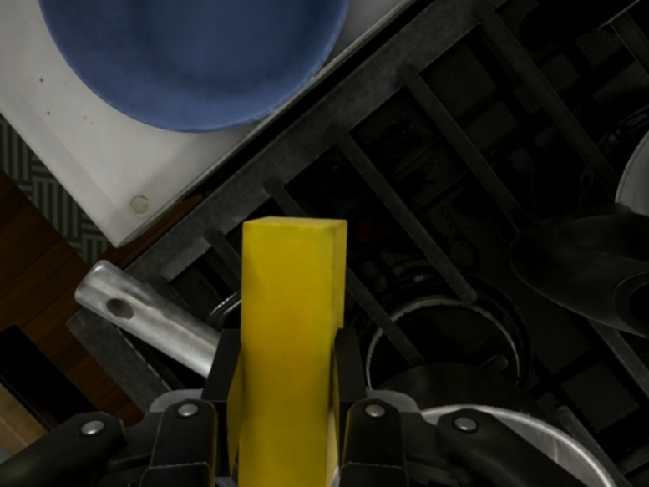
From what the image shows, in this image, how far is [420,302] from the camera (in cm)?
37.6

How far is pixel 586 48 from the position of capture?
330mm

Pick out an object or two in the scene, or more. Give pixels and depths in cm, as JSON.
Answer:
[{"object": "stovetop", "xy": [396, 58], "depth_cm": 30.0}]

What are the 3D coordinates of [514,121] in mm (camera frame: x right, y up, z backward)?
(123, 79, -344)

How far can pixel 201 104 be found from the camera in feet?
1.085

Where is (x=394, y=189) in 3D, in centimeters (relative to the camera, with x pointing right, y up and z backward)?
(4.8, 3.7, -36.2)

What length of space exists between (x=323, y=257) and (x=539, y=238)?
0.155m

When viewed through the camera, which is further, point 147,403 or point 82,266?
point 82,266

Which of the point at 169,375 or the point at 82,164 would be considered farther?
the point at 169,375

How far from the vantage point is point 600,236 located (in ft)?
0.895

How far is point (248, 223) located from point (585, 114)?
29.9cm

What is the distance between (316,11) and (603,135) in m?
0.207

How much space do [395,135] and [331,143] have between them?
2.08 inches

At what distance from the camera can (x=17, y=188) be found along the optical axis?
1338mm

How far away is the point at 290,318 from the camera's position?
0.146 metres

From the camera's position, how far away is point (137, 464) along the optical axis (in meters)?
0.107

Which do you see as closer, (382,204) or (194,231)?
(194,231)

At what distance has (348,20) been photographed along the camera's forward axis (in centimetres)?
32.9
